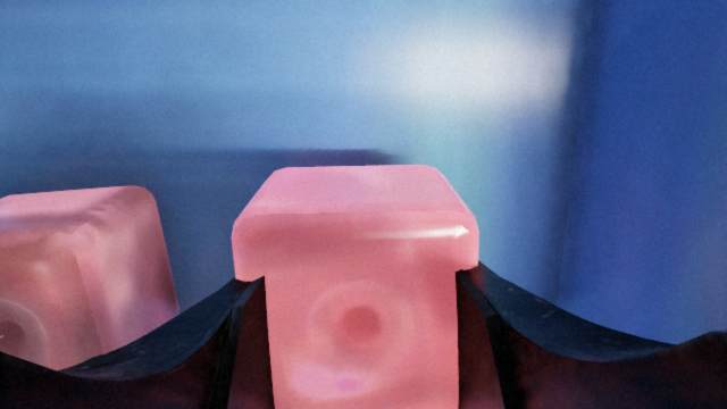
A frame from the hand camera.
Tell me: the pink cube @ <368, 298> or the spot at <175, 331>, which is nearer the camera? The spot at <175, 331>
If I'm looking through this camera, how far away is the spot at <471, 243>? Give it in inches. 4.4 inches
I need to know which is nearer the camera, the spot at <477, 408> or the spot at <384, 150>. The spot at <477, 408>
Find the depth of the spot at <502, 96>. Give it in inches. 6.8 inches
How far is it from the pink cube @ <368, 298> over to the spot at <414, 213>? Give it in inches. 0.9 inches
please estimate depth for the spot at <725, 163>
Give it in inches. 4.3 inches
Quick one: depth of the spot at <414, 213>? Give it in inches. 4.4 inches
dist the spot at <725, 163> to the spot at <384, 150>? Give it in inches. 3.9 inches
